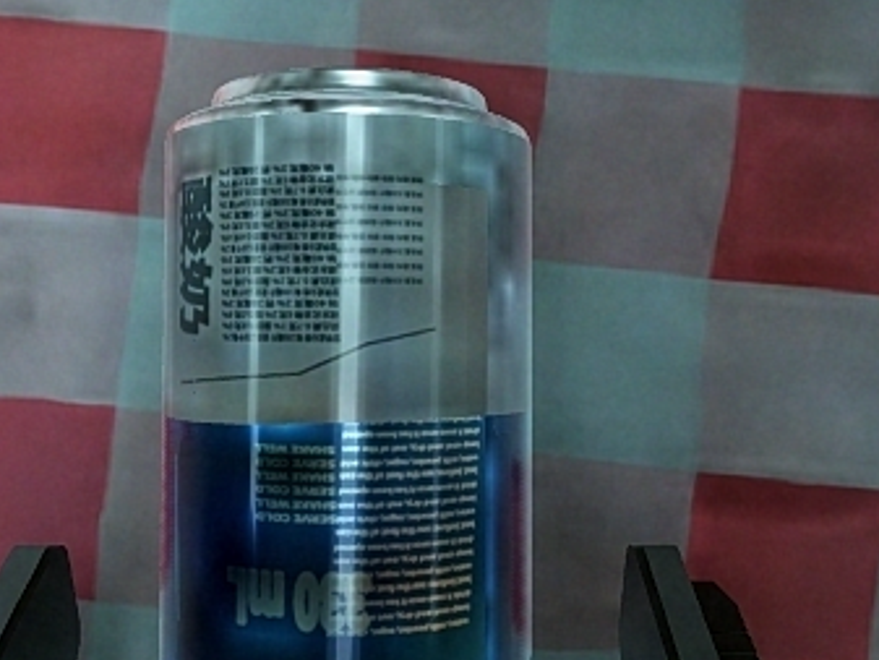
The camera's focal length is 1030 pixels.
Input: Need the vertical delta between the gripper's pointing axis and pixel (92, 363) in gripper coordinates.
Output: Up 6 millimeters.
Input: How much reach is still needed along the approach axis to get level with pixel (551, 196)?
Output: 73 millimeters.
Input: Which way is pixel (551, 196) from the gripper, left or right?
Output: Right.
Input: image from the wrist: is it up or down to get on pixel (551, 196)
Output: Up.
Input: What forward advance puts the fingertips level with pixel (92, 363)?
Output: 58 millimeters.
Input: What lateral correction lines the TCP up with pixel (92, 363)?
Output: Left 57 millimeters.
